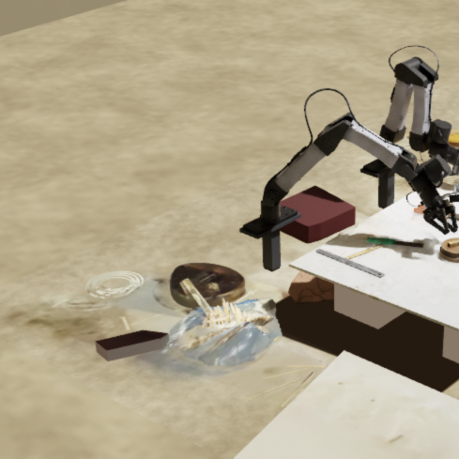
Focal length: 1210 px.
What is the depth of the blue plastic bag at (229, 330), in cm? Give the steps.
Physical size: about 34.2 cm
Edge pixels: (169, 345), (277, 320)
Apparent size = sqrt((277 - 169)^2 + (345 - 320)^2) = 111 px
Distance = focal length * physical size / apparent size = 1210 * 34.2 / 111 = 372.8 cm
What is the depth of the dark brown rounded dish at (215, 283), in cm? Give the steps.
Physical size: about 23.7 cm
Edge pixels: (170, 285), (244, 285)
Apparent size = 244 - 170 = 74 px
Distance = focal length * physical size / apparent size = 1210 * 23.7 / 74 = 387.5 cm
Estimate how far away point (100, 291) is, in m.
3.849
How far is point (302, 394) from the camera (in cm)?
339.1
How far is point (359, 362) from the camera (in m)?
3.536
